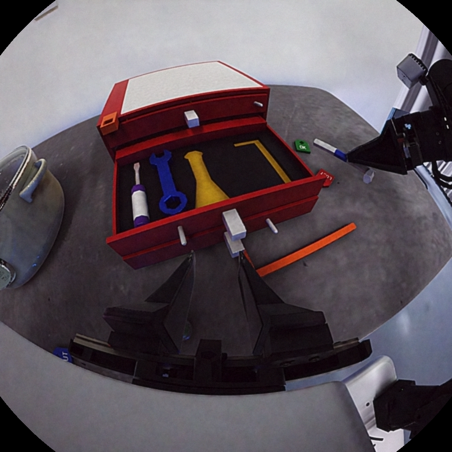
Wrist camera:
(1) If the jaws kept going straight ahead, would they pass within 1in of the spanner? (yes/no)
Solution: no
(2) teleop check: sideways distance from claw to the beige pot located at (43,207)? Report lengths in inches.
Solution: left: 10.7
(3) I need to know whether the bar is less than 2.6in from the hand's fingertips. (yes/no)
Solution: no
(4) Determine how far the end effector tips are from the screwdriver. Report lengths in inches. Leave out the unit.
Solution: 4.4
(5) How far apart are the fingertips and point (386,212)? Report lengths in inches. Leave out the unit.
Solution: 13.3
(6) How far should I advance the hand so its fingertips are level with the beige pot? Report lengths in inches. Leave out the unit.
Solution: 2.9
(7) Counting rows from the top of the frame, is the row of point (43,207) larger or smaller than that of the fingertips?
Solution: smaller
